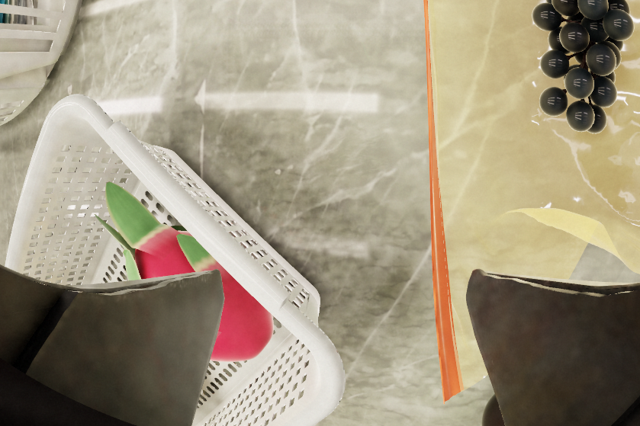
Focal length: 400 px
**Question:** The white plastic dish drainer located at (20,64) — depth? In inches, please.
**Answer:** Looks like 10.5 inches.

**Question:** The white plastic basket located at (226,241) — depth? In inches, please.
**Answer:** Looks like 7.7 inches.

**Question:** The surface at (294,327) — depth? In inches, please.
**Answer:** Looks like 7.7 inches.

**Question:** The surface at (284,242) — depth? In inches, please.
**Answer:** Looks like 12.1 inches.

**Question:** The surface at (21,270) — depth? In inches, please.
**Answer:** Looks like 11.0 inches.

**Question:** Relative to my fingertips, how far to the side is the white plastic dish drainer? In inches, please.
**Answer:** About 11.8 inches left, I think.

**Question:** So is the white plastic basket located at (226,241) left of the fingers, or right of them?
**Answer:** The white plastic basket located at (226,241)? left.

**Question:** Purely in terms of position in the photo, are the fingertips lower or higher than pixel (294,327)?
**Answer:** In the photo, the fingertips appear higher than pixel (294,327).

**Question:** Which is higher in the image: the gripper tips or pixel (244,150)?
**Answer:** In the image, pixel (244,150) appears higher than the gripper tips.

